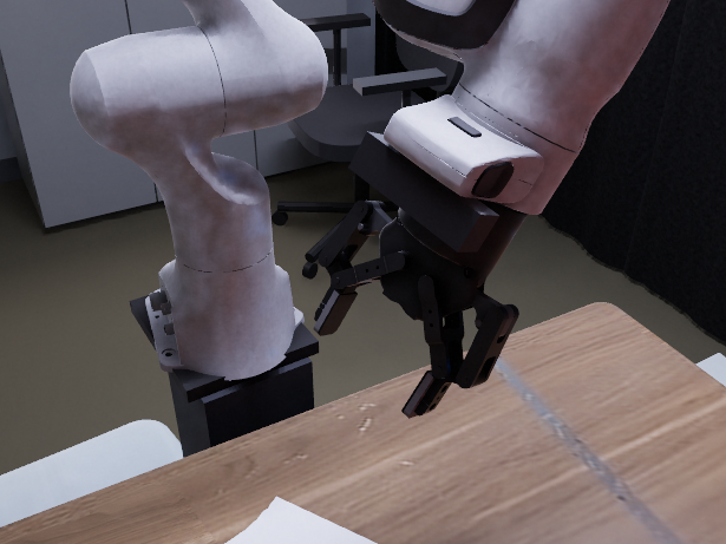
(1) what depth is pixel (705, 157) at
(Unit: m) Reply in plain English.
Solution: Close to 2.2 meters.
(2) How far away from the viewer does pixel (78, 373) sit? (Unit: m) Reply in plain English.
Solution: Maybe 2.2 meters.
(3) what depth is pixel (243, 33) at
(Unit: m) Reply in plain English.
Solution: I'd estimate 0.8 meters.
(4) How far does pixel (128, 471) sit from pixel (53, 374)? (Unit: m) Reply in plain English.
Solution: Just about 0.9 meters.
